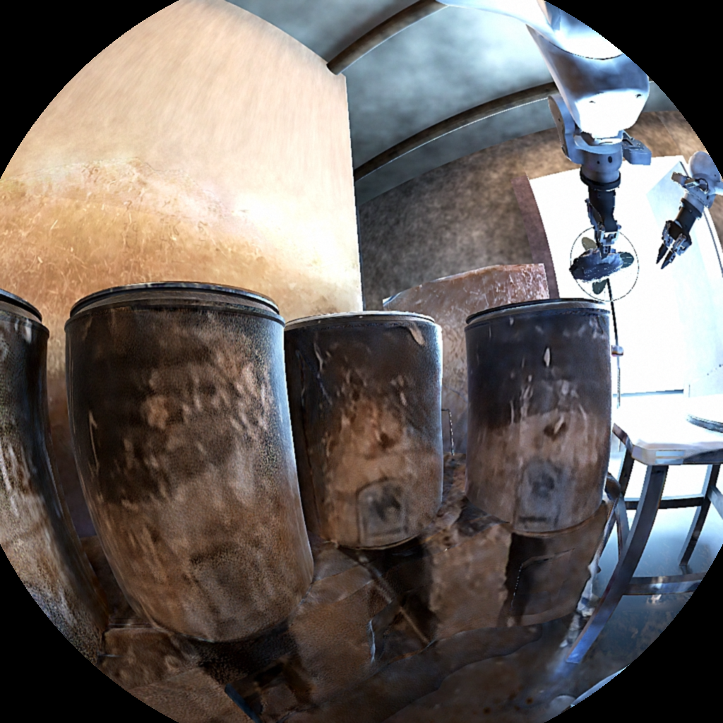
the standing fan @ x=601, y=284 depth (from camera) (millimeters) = 1534
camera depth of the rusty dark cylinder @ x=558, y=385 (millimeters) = 433
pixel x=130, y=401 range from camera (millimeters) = 222
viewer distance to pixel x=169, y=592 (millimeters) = 202
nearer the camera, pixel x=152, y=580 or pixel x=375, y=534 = pixel x=152, y=580
